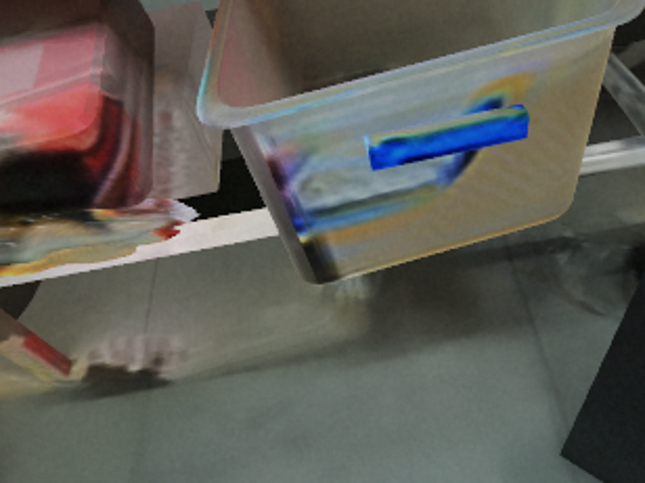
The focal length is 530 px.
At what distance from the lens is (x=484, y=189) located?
0.41 meters

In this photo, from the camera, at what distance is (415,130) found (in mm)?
326

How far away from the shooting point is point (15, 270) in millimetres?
449

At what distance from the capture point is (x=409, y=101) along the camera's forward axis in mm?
335

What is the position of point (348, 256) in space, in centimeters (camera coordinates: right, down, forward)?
(3.0, 1.2, 44.7)

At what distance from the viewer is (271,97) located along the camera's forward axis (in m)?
0.49

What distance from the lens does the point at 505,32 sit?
0.60 m

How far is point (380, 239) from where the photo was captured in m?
0.44

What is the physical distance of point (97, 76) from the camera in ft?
1.39

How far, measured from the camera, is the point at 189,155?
54.4cm
